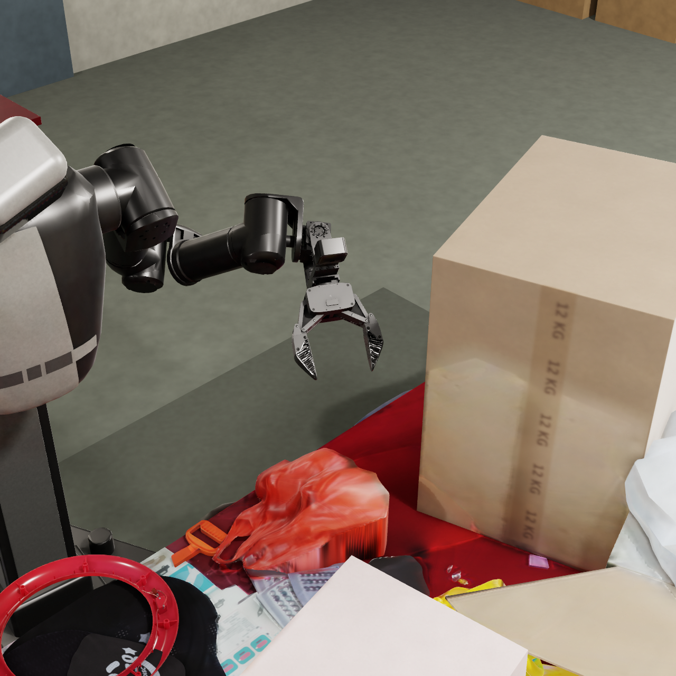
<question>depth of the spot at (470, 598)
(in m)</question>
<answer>~1.54 m.</answer>
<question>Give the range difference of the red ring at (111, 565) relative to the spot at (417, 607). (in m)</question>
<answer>~0.43 m.</answer>
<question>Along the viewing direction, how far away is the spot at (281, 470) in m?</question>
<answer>~1.85 m.</answer>
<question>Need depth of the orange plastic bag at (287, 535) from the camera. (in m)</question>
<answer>~1.78 m.</answer>
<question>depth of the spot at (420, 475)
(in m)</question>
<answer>~1.85 m.</answer>
